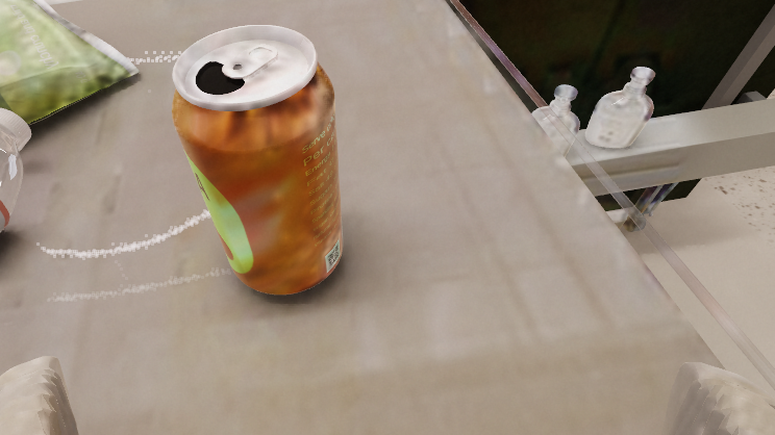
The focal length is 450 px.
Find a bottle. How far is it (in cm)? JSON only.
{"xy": [631, 112], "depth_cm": 82.2}
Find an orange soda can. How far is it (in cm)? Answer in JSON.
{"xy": [238, 97], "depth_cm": 16.3}
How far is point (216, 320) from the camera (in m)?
0.24
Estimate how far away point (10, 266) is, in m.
0.28
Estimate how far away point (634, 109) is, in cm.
81.9
